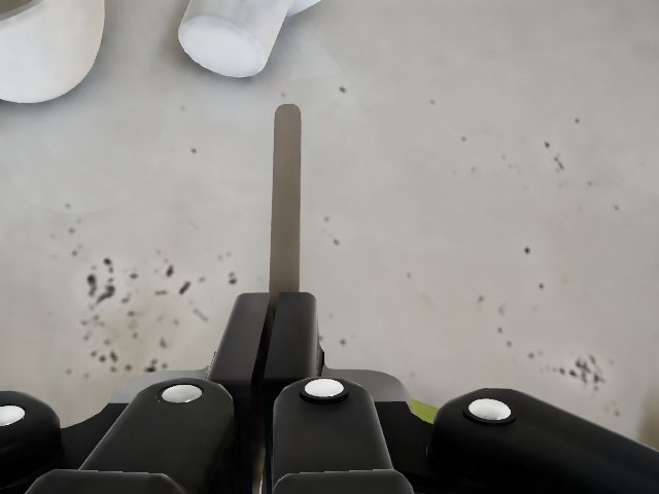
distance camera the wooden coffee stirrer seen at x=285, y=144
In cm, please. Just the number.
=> 14.9
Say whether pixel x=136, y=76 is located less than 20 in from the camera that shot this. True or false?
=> True.
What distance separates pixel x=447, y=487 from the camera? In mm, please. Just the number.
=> 73
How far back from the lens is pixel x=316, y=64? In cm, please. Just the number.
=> 23.4
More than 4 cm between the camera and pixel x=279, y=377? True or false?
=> True.
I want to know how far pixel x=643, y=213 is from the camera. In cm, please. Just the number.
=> 21.1
